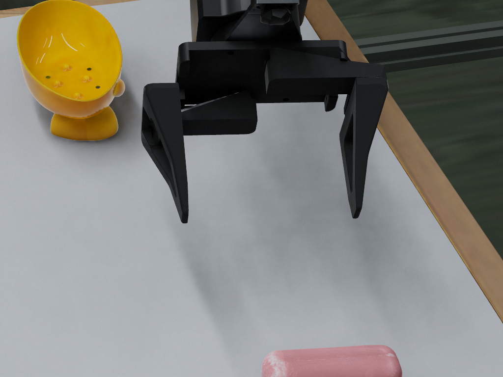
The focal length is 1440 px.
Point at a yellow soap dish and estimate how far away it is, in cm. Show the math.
Pixel: (66, 86)
Edge pixels: (23, 74), (121, 65)
Size in pixels = √((121 − 23)² + (74 − 65)²) = 98 px
True size ≈ 7.1 cm
Distance = focal length × true size ÷ size in pixels = 1440 × 7.1 ÷ 98 = 104.3 cm
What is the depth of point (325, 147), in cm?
105.6
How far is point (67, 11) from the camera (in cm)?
109.7
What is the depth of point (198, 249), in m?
0.965
